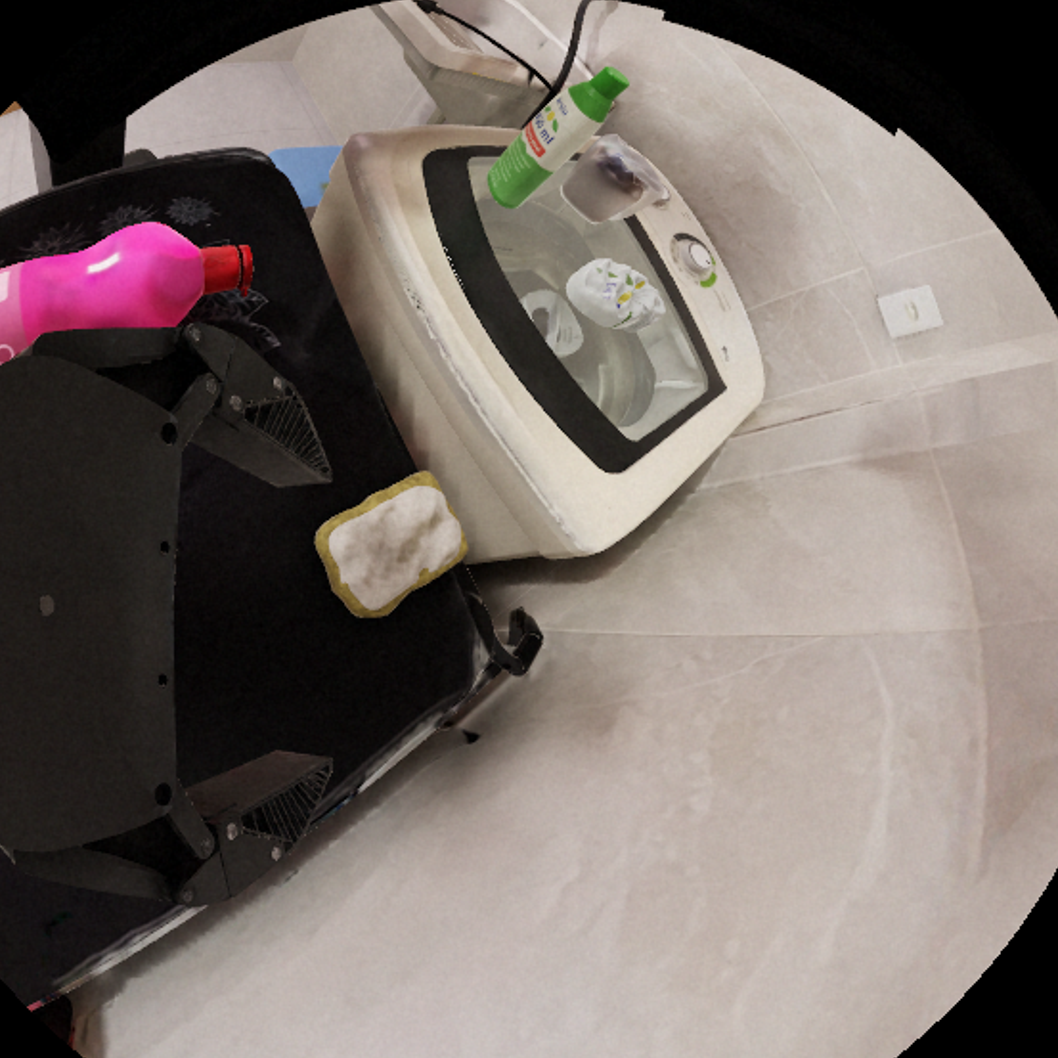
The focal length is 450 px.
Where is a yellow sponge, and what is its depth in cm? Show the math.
Position in the image: (375, 540)
Edges: (365, 501), (415, 589)
Size in pixels = √((415 - 365)² + (589 - 501)²) = 101 px
Actual size ≈ 6.2 cm
Distance from the camera = focal length · actual size / size in pixels = 450 · 6.2 / 101 = 27.6 cm
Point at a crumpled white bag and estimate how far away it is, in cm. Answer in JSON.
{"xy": [613, 297], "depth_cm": 43.6}
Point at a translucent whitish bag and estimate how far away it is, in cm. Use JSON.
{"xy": [609, 173], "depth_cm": 40.7}
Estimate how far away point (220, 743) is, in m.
0.206
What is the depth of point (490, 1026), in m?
0.129
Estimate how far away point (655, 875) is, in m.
0.185
